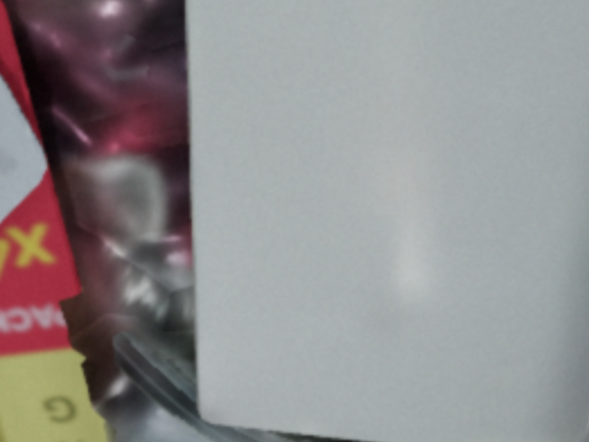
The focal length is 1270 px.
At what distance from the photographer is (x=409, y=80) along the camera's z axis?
0.379ft

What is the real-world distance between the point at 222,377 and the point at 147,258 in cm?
1.9

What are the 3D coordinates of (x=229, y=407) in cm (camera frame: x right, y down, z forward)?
(-0.7, 2.0, 13.6)

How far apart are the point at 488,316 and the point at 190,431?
0.136ft

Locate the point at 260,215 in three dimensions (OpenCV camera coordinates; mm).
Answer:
(-3, -1, 124)

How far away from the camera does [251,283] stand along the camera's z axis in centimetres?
12.8

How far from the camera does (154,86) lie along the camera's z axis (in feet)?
0.440

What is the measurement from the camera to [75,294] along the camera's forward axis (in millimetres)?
141

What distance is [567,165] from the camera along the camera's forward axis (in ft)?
0.390

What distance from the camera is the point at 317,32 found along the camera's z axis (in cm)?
11.4

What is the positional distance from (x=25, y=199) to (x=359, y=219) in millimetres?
37

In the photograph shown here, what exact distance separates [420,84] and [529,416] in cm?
3.9

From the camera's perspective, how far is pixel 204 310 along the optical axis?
0.425 feet

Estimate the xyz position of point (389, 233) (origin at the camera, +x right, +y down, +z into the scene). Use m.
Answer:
(0.009, 0.001, 0.124)

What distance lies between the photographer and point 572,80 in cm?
11.5

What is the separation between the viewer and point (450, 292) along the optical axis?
0.416 feet
